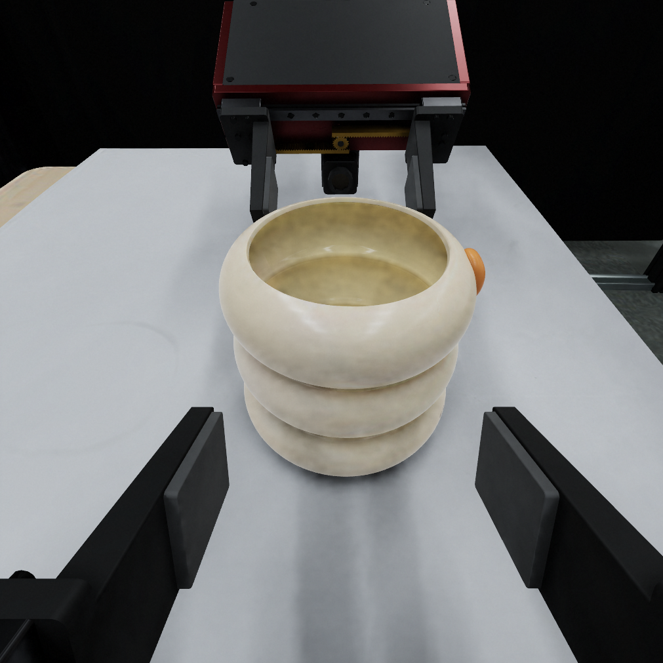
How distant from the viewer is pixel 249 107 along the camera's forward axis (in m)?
0.228

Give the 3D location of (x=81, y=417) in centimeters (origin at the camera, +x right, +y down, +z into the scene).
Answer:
(-13.4, 4.6, 21.3)

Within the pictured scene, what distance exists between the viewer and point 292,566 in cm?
16.1

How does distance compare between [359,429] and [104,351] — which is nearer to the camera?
[359,429]

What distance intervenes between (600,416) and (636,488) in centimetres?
4.0

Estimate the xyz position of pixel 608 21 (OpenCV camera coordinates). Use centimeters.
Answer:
(70.3, -78.6, 100.7)

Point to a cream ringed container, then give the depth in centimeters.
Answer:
(292, 288), 21.9 centimeters

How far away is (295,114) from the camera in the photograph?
9.29 inches

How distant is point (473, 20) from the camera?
40.09 inches

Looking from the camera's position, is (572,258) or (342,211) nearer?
(342,211)

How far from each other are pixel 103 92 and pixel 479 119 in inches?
42.80

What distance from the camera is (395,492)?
183 mm

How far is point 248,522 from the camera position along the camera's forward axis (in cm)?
17.3

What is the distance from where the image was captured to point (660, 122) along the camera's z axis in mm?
1141

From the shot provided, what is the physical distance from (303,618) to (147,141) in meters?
1.389

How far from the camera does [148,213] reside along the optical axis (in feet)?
1.252

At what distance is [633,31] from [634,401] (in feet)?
4.138

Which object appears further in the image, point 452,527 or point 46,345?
point 46,345
